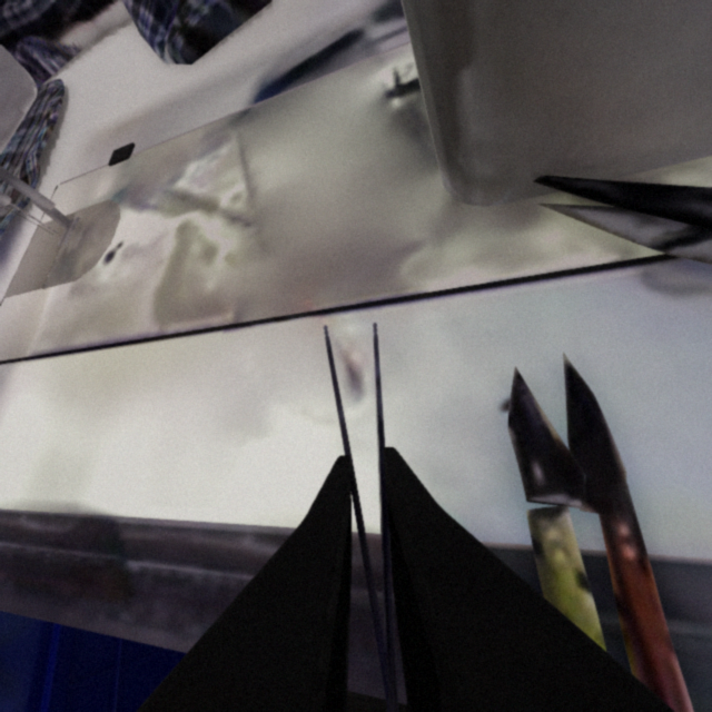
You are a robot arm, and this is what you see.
<question>What's the distance to pixel (169,268) from the camera position?
(A) 0.229 meters
(B) 1.017 meters
(C) 0.109 meters
(D) 0.483 meters</question>
<answer>A</answer>
<question>Tell me the distance between the camera and the scissors at (630,218).
(A) 0.076 meters
(B) 0.216 meters
(C) 0.128 meters</question>
<answer>C</answer>
<question>Need the farther of the tweezers at (391,662) and pixel (556,85) from the camera.
(A) pixel (556,85)
(B) the tweezers at (391,662)</question>
<answer>A</answer>
